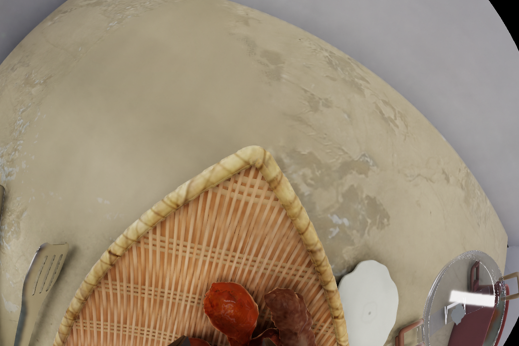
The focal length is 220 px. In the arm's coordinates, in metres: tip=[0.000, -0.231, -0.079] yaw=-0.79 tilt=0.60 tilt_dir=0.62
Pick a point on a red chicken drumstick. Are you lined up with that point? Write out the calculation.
Red chicken drumstick: pixel (240, 312)
Going straight down, the gripper lands at: (221, 325)
Error right in the image ≈ 0.011 m
Error up in the image ≈ 0.011 m
Image right, in the arm's axes = (cos(yaw), sin(yaw)) = (cos(-0.79), sin(-0.79)) = (0.704, -0.710)
Image up, in the arm's axes = (-sin(yaw), cos(yaw)) = (0.710, 0.704)
Move = error right × image right + error up × image up = 0.011 × (0.704, -0.710) + 0.011 × (0.710, 0.704) = (0.016, 0.000) m
Target = tip + move = (0.000, -0.231) + (0.016, 0.000) = (0.016, -0.231) m
Length of the move = √(0.016² + 0.000²) = 0.016 m
Lined up (within 0.02 m)? 0.016 < 0.02, so yes
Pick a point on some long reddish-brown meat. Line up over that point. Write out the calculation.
Long reddish-brown meat: pixel (285, 310)
Going straight down, the gripper lands at: (221, 325)
Error right in the image ≈ 0.032 m
Error up in the image ≈ 0.014 m
Image right, in the arm's axes = (cos(yaw), sin(yaw)) = (cos(-0.79), sin(-0.79)) = (0.704, -0.710)
Image up, in the arm's axes = (-sin(yaw), cos(yaw)) = (0.710, 0.704)
Move = error right × image right + error up × image up = 0.032 × (0.704, -0.710) + 0.014 × (0.710, 0.704) = (0.032, -0.013) m
Target = tip + move = (0.000, -0.231) + (0.032, -0.013) = (0.032, -0.244) m
Length of the move = √(0.032² + (-0.013)²) = 0.035 m
Already lined up (within 0.02 m)? 0.035 ≥ 0.02, so no
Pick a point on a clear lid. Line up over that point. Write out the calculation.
Clear lid: pixel (449, 287)
Going straight down, the gripper lands at: (221, 325)
Error right in the image ≈ 0.258 m
Error up in the image ≈ -0.027 m, ignoring height (the point only appears above the landing spot because of the viewpoint)
Image right, in the arm's axes = (cos(yaw), sin(yaw)) = (cos(-0.79), sin(-0.79)) = (0.704, -0.710)
Image up, in the arm's axes = (-sin(yaw), cos(yaw)) = (0.710, 0.704)
Move = error right × image right + error up × image up = 0.258 × (0.704, -0.710) + (-0.027) × (0.710, 0.704) = (0.162, -0.202) m
Target = tip + move = (0.000, -0.231) + (0.162, -0.202) = (0.162, -0.433) m
Length of the move = √(0.162² + (-0.202)²) = 0.259 m
Already lined up (within 0.02 m)? 0.259 ≥ 0.02, so no
